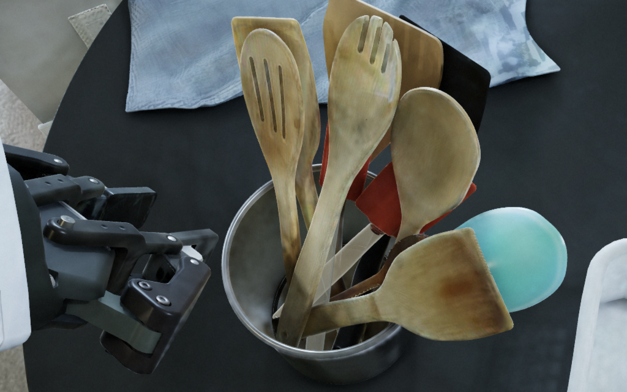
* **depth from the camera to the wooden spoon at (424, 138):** 412mm
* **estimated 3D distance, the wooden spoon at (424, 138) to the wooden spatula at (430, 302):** 96mm
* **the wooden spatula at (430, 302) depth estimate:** 400mm
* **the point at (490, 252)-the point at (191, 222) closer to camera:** the point at (490, 252)
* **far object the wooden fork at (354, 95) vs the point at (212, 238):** the wooden fork at (354, 95)
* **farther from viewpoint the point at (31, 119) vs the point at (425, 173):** the point at (31, 119)
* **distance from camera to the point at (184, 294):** 261mm
